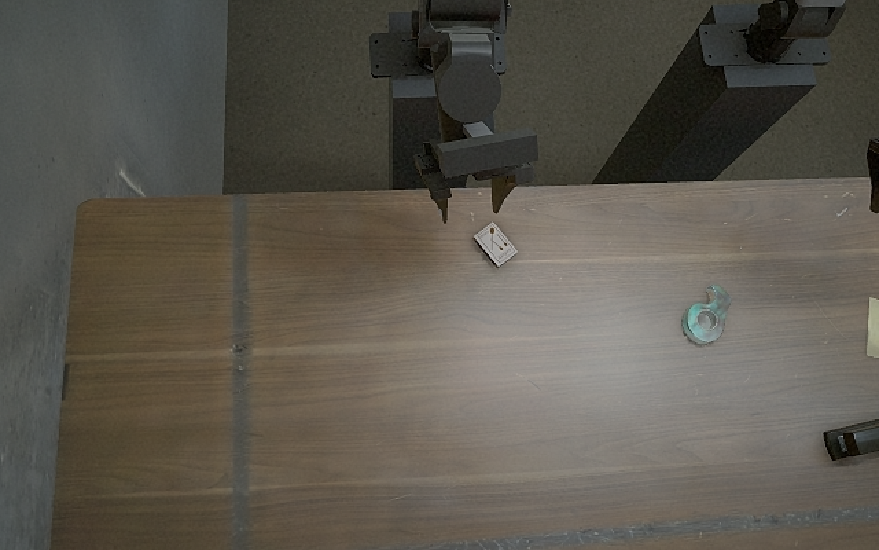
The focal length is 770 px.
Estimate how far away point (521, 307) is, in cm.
103.9
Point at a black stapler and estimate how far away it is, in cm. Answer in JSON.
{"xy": [857, 440], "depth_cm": 96.5}
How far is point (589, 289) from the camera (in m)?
1.052
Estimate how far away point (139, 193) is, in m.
1.301
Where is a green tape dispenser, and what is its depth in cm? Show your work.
Location: (710, 326)
Endpoints: (689, 337), (729, 295)
Apparent size = √((729 − 689)² + (337 − 295)²) = 58 px
True size ≈ 8.0 cm
Depth = focal length × true size / apparent size = 770 × 8.0 / 58 = 106.2 cm
